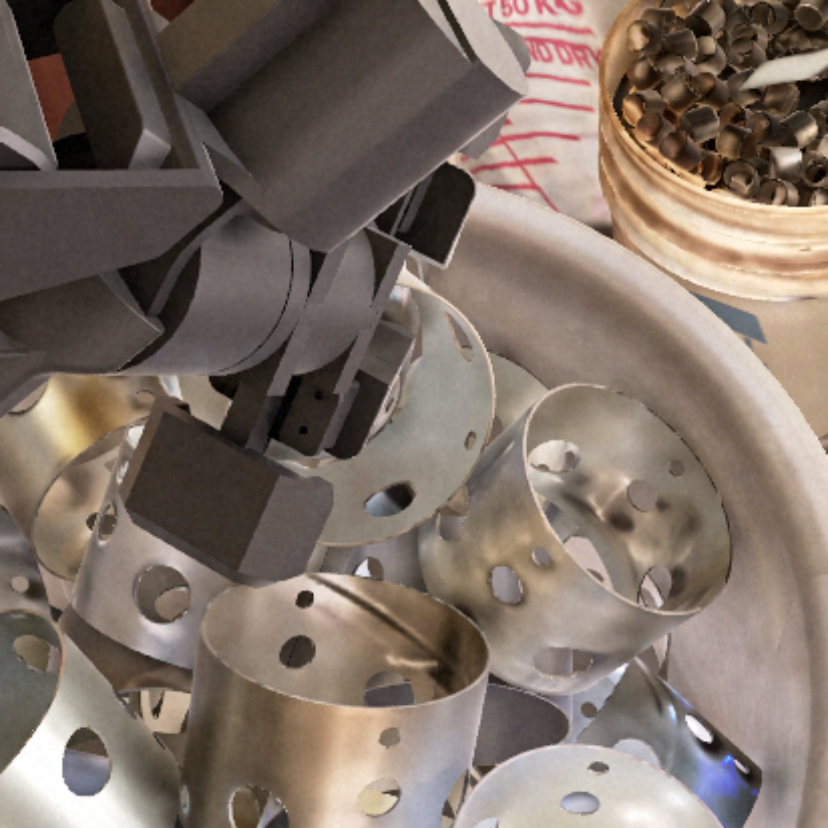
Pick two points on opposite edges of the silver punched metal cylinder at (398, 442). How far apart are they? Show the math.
True span ~ 9.7 cm
Opposite edges: (343, 546), (466, 317)
Span in pixels = sqrt((466 - 343)**2 + (546 - 317)**2) = 260 px
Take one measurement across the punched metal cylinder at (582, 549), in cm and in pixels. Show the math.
True span ~ 9.8 cm
Opposite edges: (494, 438), (655, 640)
Span in pixels = sqrt((655 - 494)**2 + (640 - 438)**2) = 258 px
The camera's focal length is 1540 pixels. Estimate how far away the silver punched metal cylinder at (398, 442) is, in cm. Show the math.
Distance = focal length * true span / span in pixels = 1540 * 9.7 / 260 = 57.5 cm
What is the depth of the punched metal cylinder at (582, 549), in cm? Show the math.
Distance = focal length * true span / span in pixels = 1540 * 9.8 / 258 = 58.5 cm
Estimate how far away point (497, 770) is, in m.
0.520
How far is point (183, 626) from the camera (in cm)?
59.1
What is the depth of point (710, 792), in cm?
59.7
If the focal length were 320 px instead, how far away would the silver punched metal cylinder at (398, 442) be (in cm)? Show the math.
Distance = focal length * true span / span in pixels = 320 * 9.7 / 260 = 11.9 cm
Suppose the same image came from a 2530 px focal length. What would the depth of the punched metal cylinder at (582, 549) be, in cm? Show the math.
Distance = focal length * true span / span in pixels = 2530 * 9.8 / 258 = 96.1 cm
